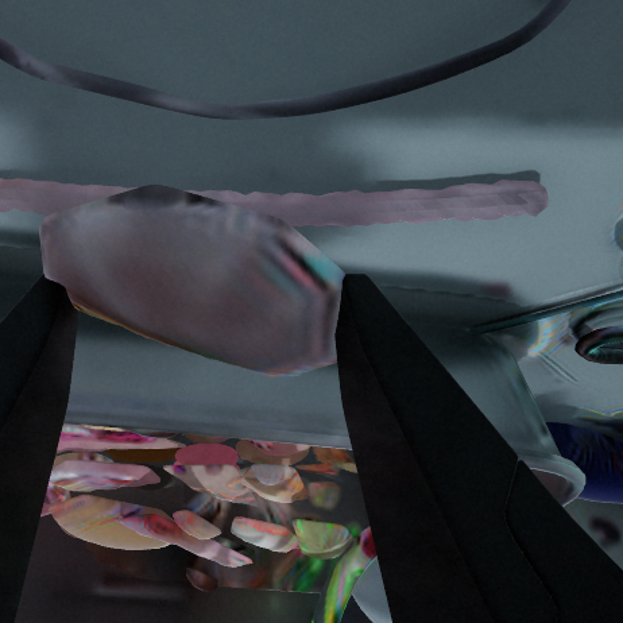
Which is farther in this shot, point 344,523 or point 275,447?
point 344,523

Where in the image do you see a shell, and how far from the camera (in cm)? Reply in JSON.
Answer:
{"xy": [227, 305], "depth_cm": 9.7}

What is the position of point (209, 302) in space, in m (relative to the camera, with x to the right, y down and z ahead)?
(-0.014, -0.002, 0.096)

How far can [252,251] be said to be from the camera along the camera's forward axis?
0.092m

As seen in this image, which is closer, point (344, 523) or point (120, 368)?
point (120, 368)

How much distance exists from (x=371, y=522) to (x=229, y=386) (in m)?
0.087

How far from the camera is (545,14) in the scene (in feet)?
0.376

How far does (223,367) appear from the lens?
0.186 m

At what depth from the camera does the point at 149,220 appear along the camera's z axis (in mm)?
86

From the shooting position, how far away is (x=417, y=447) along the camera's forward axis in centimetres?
8.0

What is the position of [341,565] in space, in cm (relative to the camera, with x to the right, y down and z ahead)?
(0.9, 9.3, 29.1)

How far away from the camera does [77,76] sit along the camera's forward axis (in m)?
0.121

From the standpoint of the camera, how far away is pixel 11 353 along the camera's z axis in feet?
0.278

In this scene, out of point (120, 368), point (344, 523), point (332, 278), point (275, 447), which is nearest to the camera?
point (332, 278)

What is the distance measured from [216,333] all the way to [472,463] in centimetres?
4.0

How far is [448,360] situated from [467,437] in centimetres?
12.7

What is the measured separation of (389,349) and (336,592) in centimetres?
22.1

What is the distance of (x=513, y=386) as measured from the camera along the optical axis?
8.26 inches
